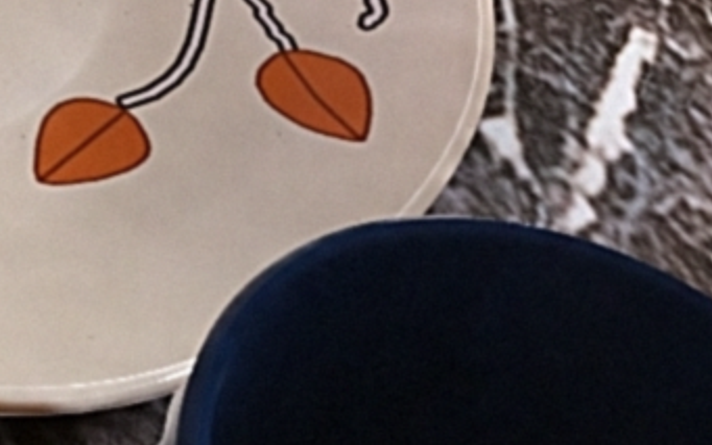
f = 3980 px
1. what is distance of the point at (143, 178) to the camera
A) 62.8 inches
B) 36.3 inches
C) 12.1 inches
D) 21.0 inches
D) 21.0 inches
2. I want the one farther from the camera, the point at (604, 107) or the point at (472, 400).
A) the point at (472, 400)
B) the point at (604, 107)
B) the point at (604, 107)
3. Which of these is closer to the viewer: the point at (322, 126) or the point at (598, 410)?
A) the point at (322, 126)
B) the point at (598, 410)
B) the point at (598, 410)
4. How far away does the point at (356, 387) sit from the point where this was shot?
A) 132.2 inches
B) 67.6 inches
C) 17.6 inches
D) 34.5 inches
C) 17.6 inches
